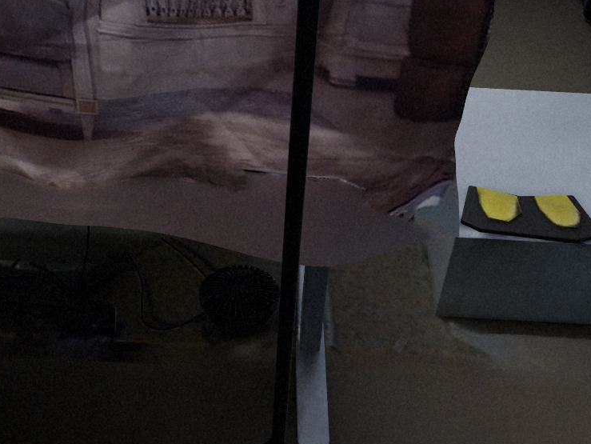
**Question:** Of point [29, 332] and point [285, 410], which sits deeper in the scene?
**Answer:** point [29, 332]

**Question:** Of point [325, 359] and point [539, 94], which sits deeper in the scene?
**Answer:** point [539, 94]

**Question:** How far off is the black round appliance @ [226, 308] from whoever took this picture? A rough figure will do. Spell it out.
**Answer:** two hundred ten centimetres

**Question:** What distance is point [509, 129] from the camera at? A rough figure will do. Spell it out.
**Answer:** two hundred twenty-nine centimetres

